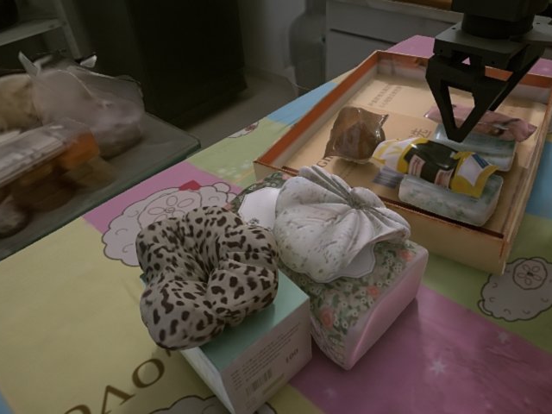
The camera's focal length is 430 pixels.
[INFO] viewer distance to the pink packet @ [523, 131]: 41.5 centimetres
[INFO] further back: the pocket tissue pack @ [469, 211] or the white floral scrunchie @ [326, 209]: the pocket tissue pack
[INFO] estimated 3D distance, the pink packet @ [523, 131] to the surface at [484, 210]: 11.4 centimetres
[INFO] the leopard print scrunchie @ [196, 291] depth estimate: 23.7 centimetres
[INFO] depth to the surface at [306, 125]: 49.2 centimetres
